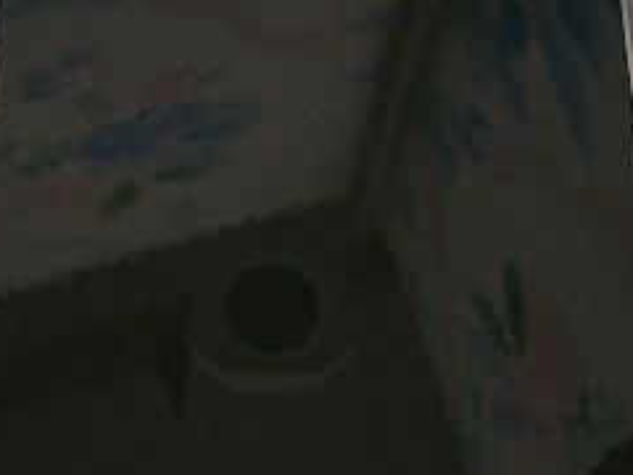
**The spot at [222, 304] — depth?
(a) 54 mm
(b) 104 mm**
b

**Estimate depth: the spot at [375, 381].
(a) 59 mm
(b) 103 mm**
b

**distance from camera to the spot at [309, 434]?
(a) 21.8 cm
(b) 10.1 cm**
b

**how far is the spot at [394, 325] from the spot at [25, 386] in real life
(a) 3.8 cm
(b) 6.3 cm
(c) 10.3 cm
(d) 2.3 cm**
a

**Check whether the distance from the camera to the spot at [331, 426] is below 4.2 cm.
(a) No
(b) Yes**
a

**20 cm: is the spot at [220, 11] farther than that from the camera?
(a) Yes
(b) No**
b

